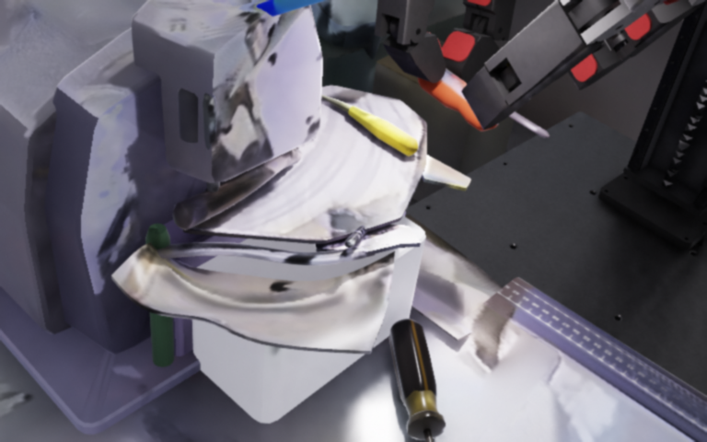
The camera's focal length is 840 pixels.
What's the camera's distance to the long screwdriver located at (414, 360)? Give it in cm. Round it. 61 cm, roughly.
What's the depth to the spot at (7, 317)? Give it in cm. Round it. It's 62 cm away.
Is the spot at (55, 250) set back farther from the camera than the spot at (567, 159)? Reply YES or NO. NO
If I'm looking through this camera, how far away is the spot at (86, 427)? Give it in cm. Round it. Around 56 cm.
camera to the spot at (155, 66) distance pls
Give it in cm. Round it. Roughly 50 cm.
From the camera's point of view, is the spot at (512, 1) or the spot at (52, 3) farther away? The spot at (512, 1) is deeper.
